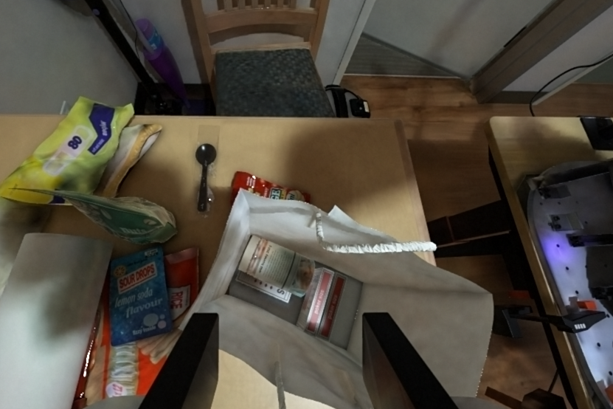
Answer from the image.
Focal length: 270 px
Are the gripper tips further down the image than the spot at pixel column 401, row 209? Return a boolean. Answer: True.
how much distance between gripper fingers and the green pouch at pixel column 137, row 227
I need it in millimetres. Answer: 312 millimetres.
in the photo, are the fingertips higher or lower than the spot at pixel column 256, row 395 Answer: Higher.
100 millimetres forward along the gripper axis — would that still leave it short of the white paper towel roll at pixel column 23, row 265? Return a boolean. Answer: True
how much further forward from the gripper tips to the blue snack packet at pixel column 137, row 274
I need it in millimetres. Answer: 328 millimetres.
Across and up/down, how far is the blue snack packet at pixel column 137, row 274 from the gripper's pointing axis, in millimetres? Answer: 220 millimetres left, then 112 millimetres down.
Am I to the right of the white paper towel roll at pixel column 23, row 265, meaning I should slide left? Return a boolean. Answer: True
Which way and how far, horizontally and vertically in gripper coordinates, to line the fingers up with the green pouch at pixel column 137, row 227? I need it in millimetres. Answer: 179 millimetres left, then 22 millimetres down.
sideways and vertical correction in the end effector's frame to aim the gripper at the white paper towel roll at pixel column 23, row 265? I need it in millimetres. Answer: 318 millimetres left, then 69 millimetres down.
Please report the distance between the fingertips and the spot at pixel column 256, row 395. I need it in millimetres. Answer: 411 millimetres.
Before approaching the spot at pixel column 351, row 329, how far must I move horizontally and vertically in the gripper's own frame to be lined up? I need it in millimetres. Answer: 114 millimetres right, then 207 millimetres down.
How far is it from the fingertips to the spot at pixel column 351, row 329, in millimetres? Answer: 415 millimetres.
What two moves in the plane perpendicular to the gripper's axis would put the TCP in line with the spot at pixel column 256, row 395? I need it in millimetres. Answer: 35 millimetres left, then 280 millimetres down.
